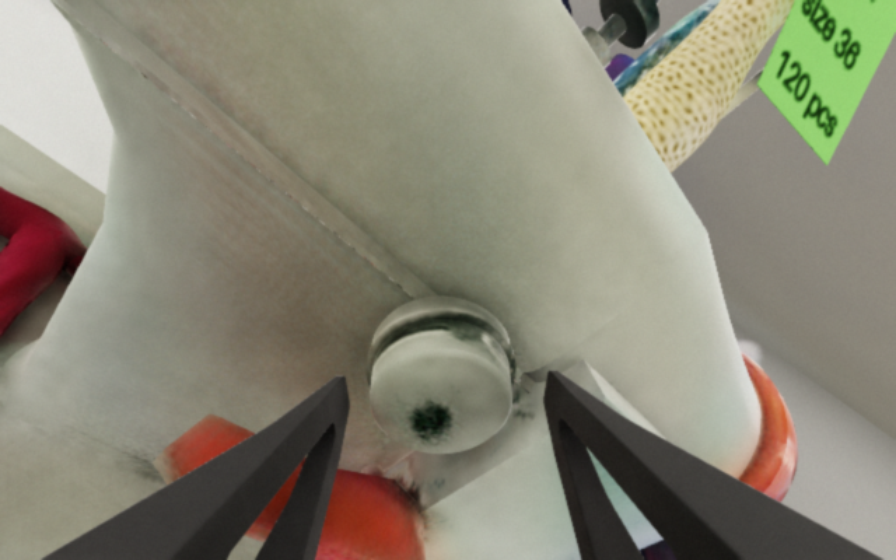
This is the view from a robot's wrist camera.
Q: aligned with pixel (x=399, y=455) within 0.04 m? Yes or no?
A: no
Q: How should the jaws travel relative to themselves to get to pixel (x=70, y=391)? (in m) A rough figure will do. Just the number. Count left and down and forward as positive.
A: [0.15, 0.02, 0.02]
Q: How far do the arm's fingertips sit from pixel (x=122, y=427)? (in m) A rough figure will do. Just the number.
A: 0.14
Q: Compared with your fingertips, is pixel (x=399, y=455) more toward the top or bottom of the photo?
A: bottom
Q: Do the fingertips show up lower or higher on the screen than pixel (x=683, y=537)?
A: higher
